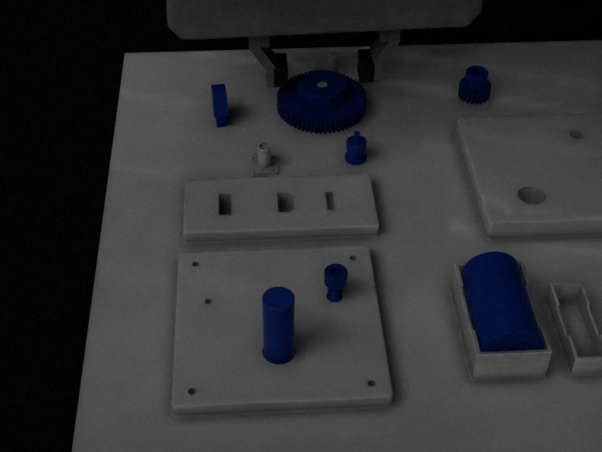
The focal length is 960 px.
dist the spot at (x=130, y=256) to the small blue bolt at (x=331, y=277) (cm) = 13
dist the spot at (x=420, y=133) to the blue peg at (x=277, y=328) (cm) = 23
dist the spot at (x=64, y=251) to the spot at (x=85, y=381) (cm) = 11
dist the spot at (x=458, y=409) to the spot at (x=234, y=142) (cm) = 25
